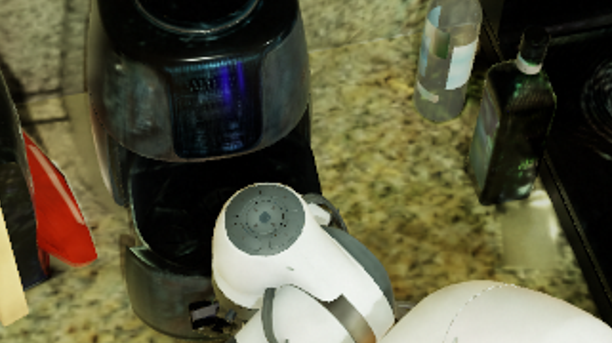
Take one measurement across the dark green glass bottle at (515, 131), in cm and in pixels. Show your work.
Real span ≈ 9.4 cm
Edge pixels: (476, 122), (546, 138)
Apparent span = √((546 - 476)² + (138 - 122)²) = 72 px
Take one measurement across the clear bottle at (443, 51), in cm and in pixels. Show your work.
Real span ≈ 7.5 cm
Edge pixels: (419, 47), (474, 58)
Apparent span = √((474 - 419)² + (58 - 47)²) = 56 px
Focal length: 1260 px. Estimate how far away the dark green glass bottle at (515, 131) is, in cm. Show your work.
Depth = focal length · real span / apparent span = 1260 · 9.4 / 72 = 164.5 cm
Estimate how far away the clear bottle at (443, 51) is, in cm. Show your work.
Depth = focal length · real span / apparent span = 1260 · 7.5 / 56 = 168.8 cm
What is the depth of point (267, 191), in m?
1.089
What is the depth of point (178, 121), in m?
1.425
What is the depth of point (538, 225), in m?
1.672
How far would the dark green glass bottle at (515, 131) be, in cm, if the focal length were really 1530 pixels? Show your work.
Depth = focal length · real span / apparent span = 1530 · 9.4 / 72 = 199.8 cm
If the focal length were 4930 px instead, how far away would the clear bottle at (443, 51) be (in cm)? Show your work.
Depth = focal length · real span / apparent span = 4930 · 7.5 / 56 = 660.3 cm
